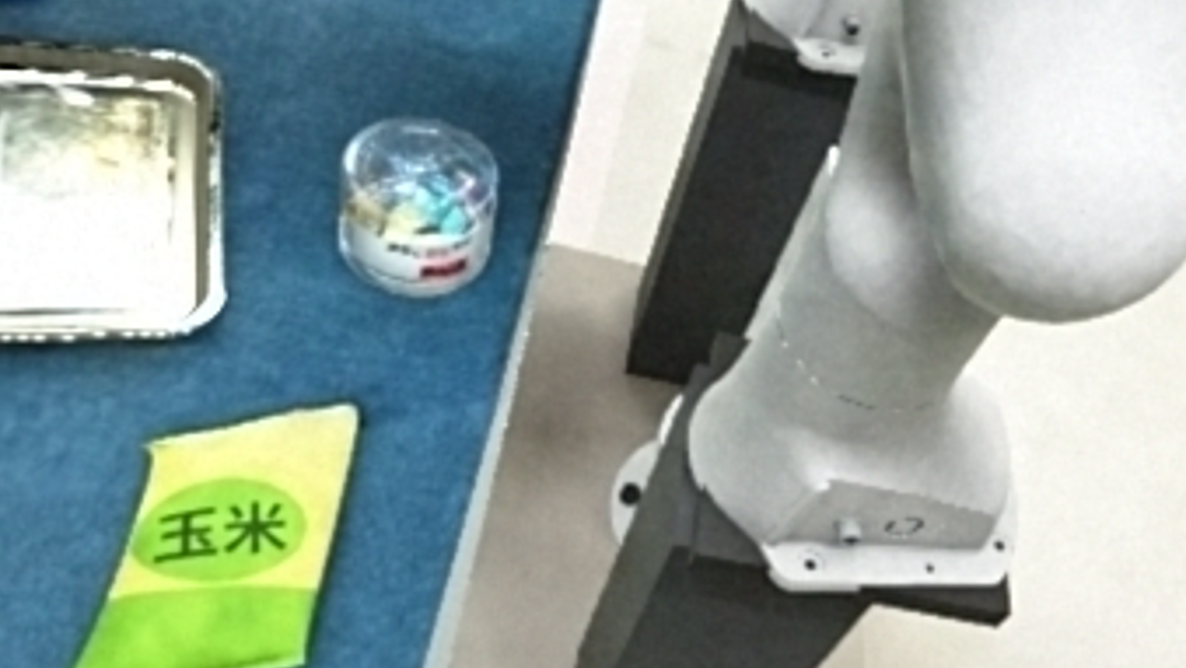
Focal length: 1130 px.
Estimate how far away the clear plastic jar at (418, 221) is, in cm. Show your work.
Physical span ≈ 11.0 cm
Opposite edges: (418, 119), (418, 282)
Span in pixels = 282 − 119 = 163 px
Depth = focal length × physical span ÷ span in pixels = 1130 × 11.0 ÷ 163 = 76.3 cm
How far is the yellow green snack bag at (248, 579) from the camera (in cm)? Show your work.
Physical span ≈ 10.0 cm
Opposite edges: (130, 536), (314, 604)
Span in pixels = √((314 − 130)² + (604 − 536)²) = 196 px
Depth = focal length × physical span ÷ span in pixels = 1130 × 10.0 ÷ 196 = 57.7 cm
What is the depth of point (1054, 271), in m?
0.40
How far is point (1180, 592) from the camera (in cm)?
167.3
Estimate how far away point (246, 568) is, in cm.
58.3
